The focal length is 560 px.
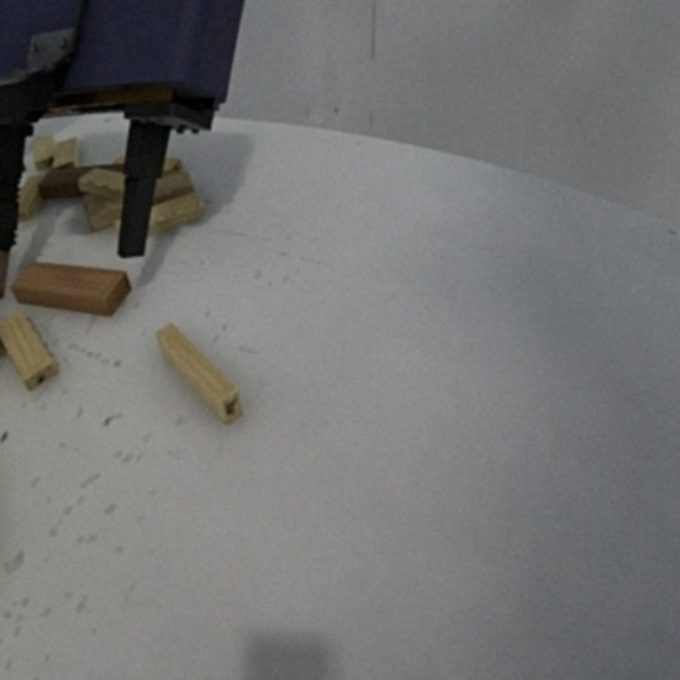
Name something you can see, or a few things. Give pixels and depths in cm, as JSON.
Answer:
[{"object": "reddish-brown wooden block", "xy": [67, 289], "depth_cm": 26.2}]

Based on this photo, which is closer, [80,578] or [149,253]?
[80,578]

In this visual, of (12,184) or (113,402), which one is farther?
(12,184)

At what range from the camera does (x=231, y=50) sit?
237 mm

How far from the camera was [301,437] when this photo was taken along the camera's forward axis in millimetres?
215

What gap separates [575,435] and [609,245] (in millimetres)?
157

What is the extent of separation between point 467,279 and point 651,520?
0.149 metres

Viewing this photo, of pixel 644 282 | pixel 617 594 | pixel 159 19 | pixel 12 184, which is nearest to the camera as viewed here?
pixel 617 594

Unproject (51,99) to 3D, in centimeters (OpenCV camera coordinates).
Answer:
(-12.3, -11.3, 21.3)

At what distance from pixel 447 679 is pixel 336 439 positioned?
0.099 metres

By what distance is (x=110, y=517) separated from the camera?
0.189 m

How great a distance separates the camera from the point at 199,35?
0.209 meters

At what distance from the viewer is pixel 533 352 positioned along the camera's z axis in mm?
250

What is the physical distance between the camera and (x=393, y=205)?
0.334m

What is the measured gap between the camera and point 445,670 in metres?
0.152

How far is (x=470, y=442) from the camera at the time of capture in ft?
0.702

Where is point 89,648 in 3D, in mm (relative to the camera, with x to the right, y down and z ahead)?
(-85, 99, 153)

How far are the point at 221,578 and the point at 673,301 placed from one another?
280 millimetres
